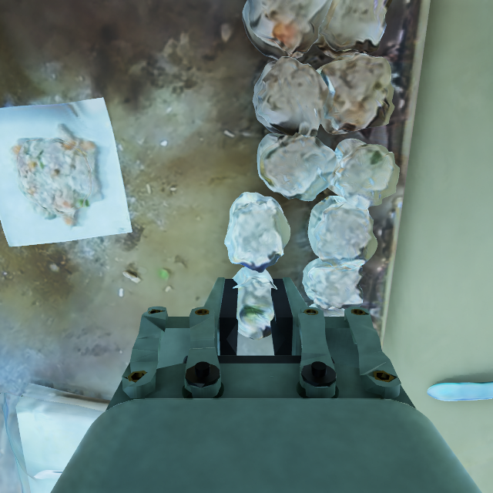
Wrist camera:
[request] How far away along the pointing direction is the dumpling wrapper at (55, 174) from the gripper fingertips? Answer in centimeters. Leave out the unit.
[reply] 0.8
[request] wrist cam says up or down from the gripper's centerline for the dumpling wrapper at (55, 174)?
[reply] up
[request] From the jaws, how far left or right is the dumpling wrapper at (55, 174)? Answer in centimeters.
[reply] 10.8 to the left
